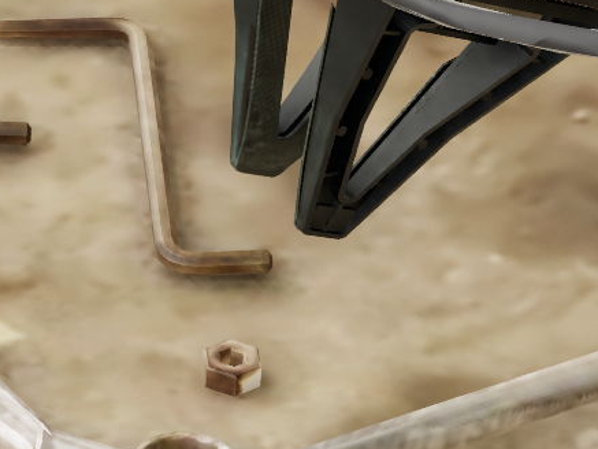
Depth estimate for the hex nut @ (238, 366), please. Measure in m. 1.046 m
Depth estimate for the hex key @ (138, 62), please. Measure in m. 1.146 m
Depth estimate for the point at (74, 333), please. Measure in m. 1.063 m
Depth estimate for the point at (433, 208), please. Measure in m. 1.113 m
Depth estimate for the point at (262, 275), please. Measure in m. 1.086 m
Depth estimate for the point at (6, 334), please. Measure in m. 1.060 m
I want to know how far the point at (439, 92) is from the camera. Measure in m. 1.020 m
